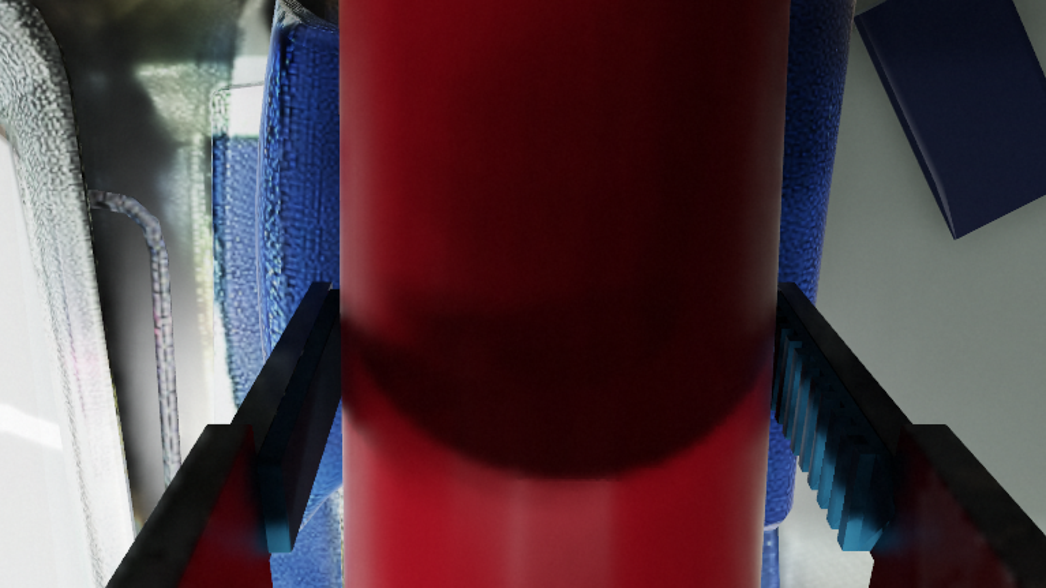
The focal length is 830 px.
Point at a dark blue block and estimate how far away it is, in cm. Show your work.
Location: (986, 167)
Endpoints: (900, 124), (1038, 61)
Apparent size = √((1038 − 900)² + (124 − 61)²) = 152 px
Real size ≈ 3.6 cm
Depth = focal length × real size ÷ apparent size = 830 × 3.6 ÷ 152 = 19.7 cm
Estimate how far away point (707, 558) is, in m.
0.12
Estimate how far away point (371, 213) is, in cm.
12.3
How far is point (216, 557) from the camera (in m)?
0.09
